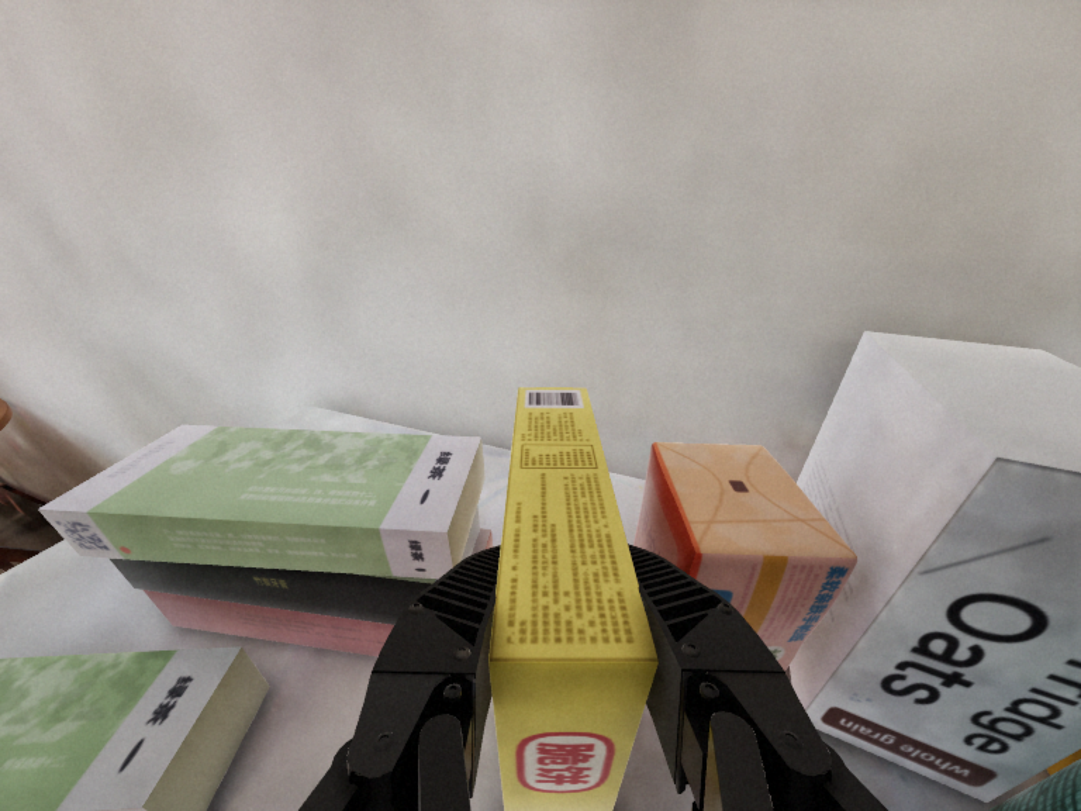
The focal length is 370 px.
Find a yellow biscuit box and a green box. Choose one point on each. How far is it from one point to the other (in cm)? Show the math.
Yellow biscuit box: pixel (563, 737), depth ~ 10.8 cm
Green box: pixel (410, 476), depth ~ 18.4 cm
Gap across the image ~ 9.5 cm
Depth gap = 18.4 - 10.8 = 7.6 cm
Straight-line distance = sqrt(gap across the image**2 + depth gap**2) = sqrt(9.5**2 + 7.6**2) = 12.2 cm
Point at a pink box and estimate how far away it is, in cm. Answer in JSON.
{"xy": [342, 638], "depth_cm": 20.3}
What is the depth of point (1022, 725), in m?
0.14
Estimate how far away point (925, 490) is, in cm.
12.9
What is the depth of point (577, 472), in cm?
15.3
